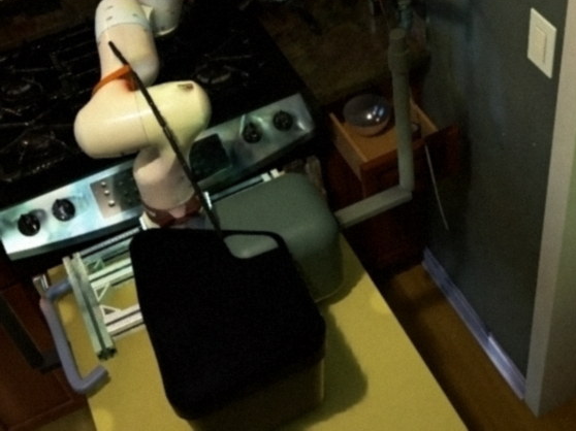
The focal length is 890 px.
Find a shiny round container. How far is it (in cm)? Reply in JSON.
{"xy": [369, 107], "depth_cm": 227.8}
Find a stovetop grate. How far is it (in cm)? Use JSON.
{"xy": [64, 93], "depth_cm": 214.9}
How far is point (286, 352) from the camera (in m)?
1.434
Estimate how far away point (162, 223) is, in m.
1.761
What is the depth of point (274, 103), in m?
2.081
